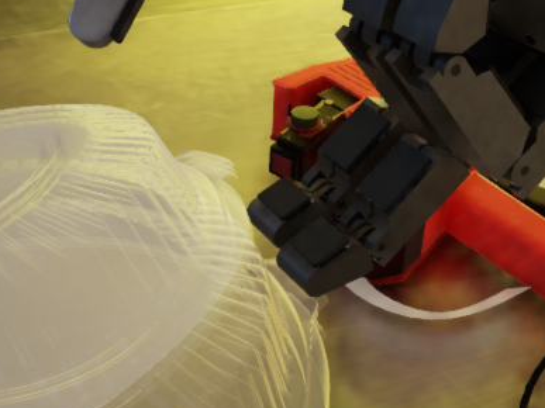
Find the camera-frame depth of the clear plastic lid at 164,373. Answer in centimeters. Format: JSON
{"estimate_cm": 33.9}
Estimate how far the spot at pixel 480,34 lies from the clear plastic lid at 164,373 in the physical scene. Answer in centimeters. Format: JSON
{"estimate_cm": 14.9}
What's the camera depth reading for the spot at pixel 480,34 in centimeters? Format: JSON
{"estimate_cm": 31.9}
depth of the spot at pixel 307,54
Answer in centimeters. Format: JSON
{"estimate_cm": 71.2}
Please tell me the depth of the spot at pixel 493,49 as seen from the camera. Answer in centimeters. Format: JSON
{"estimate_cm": 37.8}
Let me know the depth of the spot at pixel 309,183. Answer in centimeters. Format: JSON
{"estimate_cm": 45.4}
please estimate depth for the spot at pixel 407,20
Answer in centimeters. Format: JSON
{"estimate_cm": 32.3}
